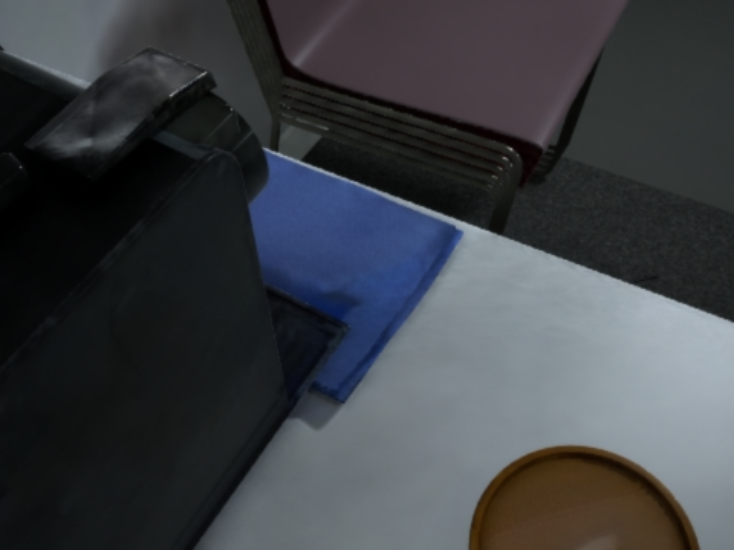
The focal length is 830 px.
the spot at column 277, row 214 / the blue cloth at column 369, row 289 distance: 11 centimetres
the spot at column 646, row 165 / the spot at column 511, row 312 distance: 150 centimetres
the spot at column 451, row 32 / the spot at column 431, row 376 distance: 97 centimetres
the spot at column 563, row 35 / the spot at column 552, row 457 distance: 113 centimetres
